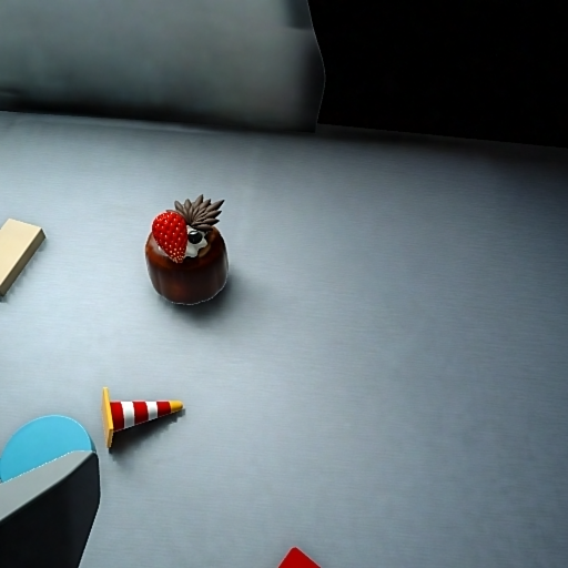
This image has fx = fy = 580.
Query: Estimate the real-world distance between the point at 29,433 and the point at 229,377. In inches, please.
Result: 4.9
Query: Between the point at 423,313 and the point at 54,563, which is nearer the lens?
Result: point at 54,563
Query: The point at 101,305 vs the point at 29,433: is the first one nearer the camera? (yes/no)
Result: No
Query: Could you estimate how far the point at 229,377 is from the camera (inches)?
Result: 15.0
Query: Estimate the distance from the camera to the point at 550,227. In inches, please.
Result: 18.5
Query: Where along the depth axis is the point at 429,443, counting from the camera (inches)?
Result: 14.3
